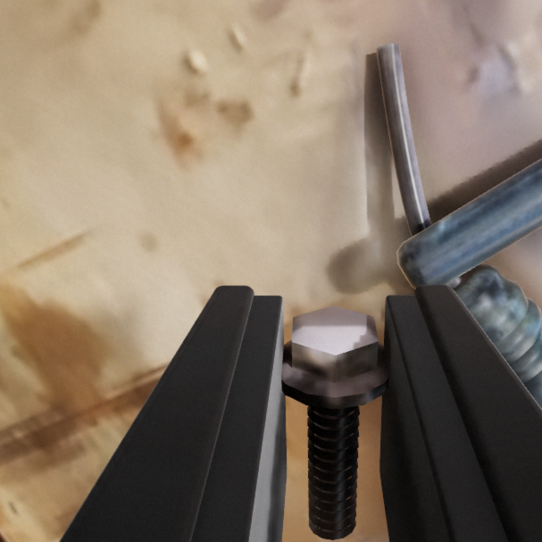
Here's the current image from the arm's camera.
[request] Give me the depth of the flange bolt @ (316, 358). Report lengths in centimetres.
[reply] 6.6 cm
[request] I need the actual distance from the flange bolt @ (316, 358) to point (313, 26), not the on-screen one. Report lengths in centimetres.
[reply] 10.5 cm
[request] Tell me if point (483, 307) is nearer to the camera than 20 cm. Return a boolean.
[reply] true
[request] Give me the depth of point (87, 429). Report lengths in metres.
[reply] 0.193 m
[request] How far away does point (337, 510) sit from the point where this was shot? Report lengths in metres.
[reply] 0.076 m
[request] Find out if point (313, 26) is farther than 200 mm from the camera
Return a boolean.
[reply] false
